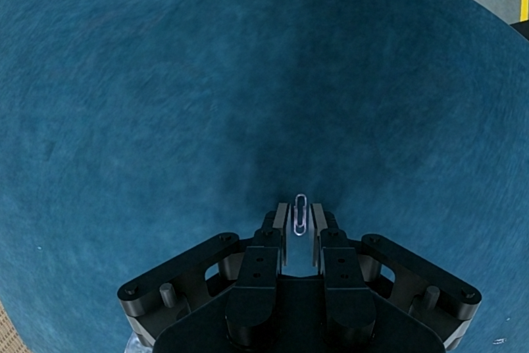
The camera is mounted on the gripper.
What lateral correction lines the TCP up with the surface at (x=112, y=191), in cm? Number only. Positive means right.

-14.2

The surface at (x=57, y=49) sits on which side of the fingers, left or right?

left

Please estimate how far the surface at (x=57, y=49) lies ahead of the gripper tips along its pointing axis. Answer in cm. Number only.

1.5

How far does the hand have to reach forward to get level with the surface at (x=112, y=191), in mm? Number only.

14

